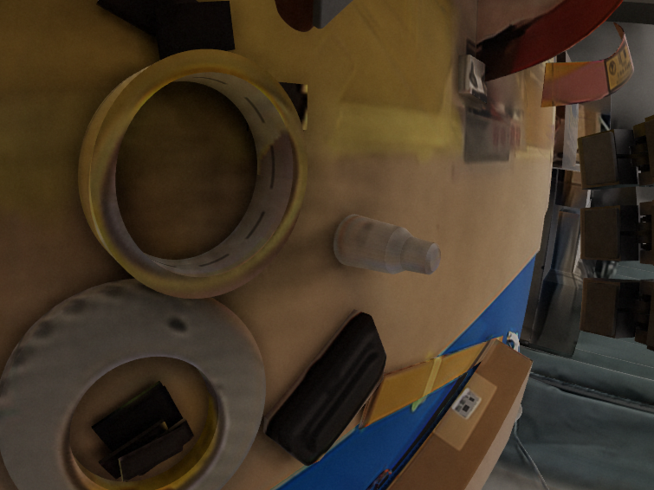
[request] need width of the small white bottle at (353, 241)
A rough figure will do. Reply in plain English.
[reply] Around 3cm across.
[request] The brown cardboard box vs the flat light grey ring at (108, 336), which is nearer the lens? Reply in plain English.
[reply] The flat light grey ring.
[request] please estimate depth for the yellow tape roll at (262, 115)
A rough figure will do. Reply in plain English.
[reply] The depth is 15cm.
